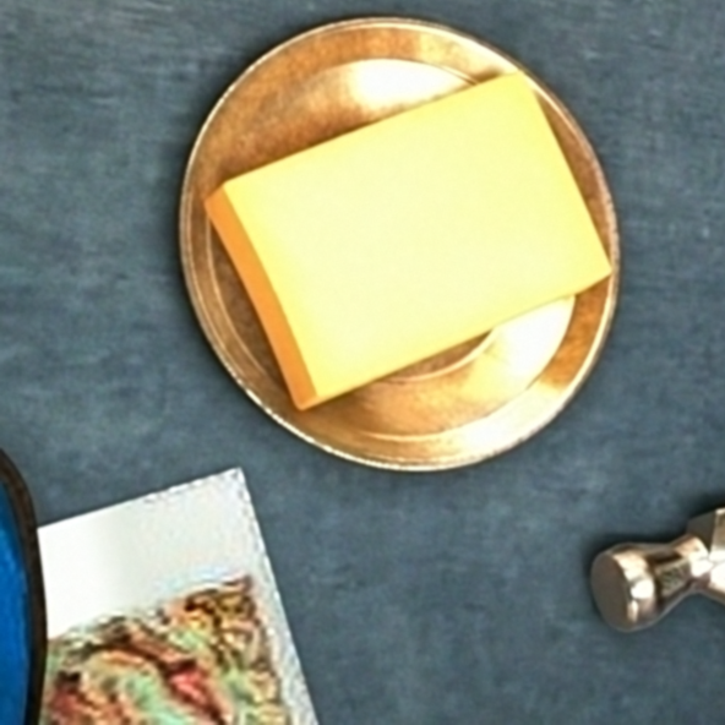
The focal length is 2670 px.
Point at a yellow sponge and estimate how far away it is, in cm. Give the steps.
Location: (316, 259)
Edge pixels: (252, 301), (568, 167)
Size in pixels = √((568 − 252)² + (301 − 167)²) = 343 px
True size ≈ 10.4 cm
Depth = focal length × true size ÷ size in pixels = 2670 × 10.4 ÷ 343 = 81.0 cm
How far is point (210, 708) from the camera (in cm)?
75.0
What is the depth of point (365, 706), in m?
0.77
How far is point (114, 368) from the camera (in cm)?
77.0
